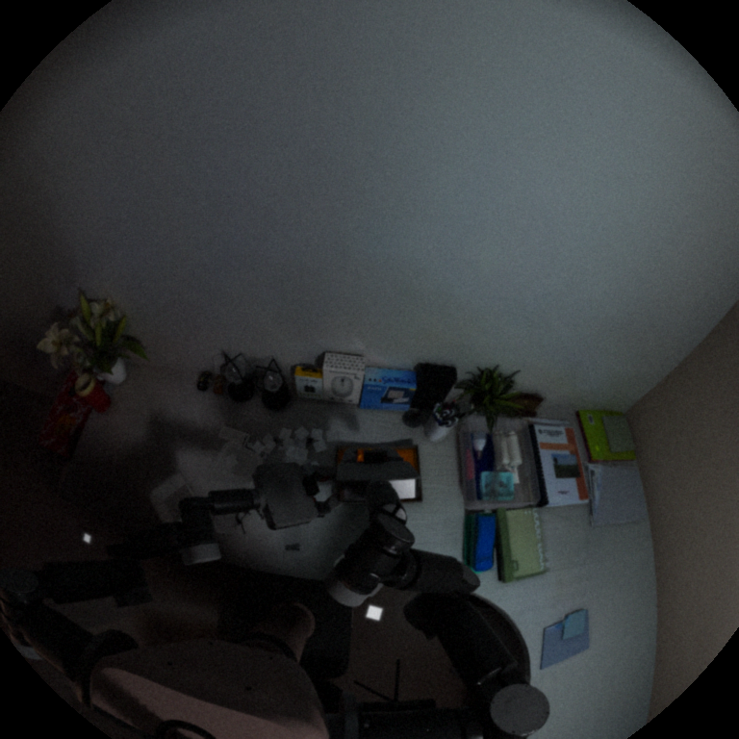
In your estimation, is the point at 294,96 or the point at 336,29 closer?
the point at 336,29

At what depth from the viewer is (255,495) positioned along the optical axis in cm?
57.4

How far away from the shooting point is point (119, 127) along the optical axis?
0.339 metres

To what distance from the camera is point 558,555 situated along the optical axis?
75.9 centimetres

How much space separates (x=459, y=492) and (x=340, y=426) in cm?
42.8

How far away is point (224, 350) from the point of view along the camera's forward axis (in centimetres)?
91.4

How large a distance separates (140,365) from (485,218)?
124.8 centimetres

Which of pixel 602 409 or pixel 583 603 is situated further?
pixel 602 409

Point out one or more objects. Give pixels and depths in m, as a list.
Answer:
- blue flat box (389, 385): 0.907 m
- light green notebook (516, 546): 0.747 m
- flat blue packet (569, 649): 0.548 m
- clear storage box (526, 488): 0.866 m

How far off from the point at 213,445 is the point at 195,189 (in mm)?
725

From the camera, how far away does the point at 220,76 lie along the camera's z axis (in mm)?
310

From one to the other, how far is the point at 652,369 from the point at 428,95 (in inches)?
48.44

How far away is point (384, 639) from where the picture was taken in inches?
43.20

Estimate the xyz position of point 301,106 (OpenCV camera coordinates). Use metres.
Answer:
(-0.113, -0.437, 0.377)

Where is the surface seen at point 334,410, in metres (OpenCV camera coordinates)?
(-0.114, 0.133, 0.999)

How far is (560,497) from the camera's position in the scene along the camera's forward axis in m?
0.845

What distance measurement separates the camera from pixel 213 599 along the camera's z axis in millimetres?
1093

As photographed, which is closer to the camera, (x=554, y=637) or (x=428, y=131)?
(x=428, y=131)
